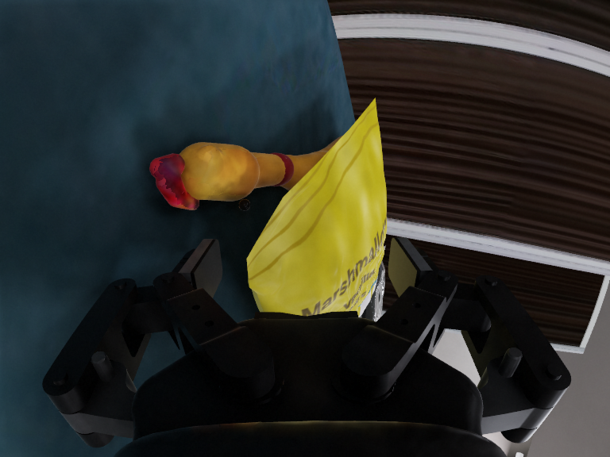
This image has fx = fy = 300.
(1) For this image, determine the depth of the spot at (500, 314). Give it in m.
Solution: 0.078
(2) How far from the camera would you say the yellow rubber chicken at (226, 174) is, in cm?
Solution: 12.9
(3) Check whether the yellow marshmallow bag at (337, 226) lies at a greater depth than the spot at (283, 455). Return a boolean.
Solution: true
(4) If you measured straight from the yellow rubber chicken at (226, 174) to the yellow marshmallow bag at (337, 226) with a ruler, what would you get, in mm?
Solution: 84
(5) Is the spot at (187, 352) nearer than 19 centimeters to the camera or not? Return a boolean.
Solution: true
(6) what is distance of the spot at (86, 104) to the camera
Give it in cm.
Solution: 8.4
